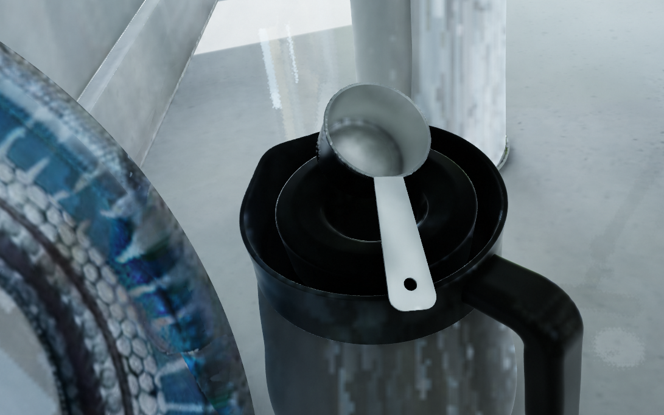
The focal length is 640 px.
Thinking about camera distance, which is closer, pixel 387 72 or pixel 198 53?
pixel 387 72

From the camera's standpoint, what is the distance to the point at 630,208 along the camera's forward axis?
530mm

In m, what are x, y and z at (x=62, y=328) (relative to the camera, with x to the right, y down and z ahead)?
(-0.136, 0.061, 0.320)

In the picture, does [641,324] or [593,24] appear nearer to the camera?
[641,324]

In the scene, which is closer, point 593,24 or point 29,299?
point 29,299

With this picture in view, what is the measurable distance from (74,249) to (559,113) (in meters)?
0.487

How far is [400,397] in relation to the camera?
308mm

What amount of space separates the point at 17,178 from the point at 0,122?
0.034 metres

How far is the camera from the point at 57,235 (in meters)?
0.344

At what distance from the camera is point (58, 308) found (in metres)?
0.323

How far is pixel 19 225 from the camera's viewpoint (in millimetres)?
325

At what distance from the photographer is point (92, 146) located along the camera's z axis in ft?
1.263

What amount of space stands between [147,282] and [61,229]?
6.4 centimetres

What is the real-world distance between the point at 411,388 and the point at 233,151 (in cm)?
41.0

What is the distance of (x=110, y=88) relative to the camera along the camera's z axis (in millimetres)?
602

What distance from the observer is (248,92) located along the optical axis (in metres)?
0.750

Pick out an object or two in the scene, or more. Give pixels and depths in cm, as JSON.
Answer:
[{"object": "steel scoop", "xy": [371, 127], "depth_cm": 32.2}]

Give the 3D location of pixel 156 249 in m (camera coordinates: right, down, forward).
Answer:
(-0.112, 0.027, 0.402)
